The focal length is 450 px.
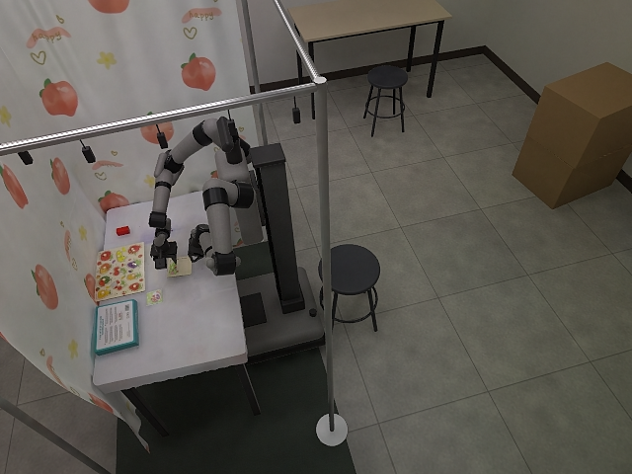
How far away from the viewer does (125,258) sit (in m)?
2.065

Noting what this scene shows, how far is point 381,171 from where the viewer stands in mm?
3514

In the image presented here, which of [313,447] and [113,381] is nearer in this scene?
[113,381]

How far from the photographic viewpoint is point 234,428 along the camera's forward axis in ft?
7.471

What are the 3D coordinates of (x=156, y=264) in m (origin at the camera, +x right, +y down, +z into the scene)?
(-0.638, 0.109, 1.820)

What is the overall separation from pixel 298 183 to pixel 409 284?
46.97 inches

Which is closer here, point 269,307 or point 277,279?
point 277,279

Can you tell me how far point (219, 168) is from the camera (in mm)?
1710

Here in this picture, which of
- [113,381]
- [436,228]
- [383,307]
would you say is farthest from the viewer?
[436,228]

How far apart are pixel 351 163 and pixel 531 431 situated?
2.195 m

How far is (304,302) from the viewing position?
2440mm

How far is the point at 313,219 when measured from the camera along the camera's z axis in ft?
10.512

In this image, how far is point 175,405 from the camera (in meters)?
2.365

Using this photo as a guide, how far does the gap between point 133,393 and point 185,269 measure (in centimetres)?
55.0

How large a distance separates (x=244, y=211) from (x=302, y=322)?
851mm

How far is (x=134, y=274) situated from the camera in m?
2.003

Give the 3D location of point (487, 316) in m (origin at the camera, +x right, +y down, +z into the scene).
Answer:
(0.996, 0.462, 2.643)
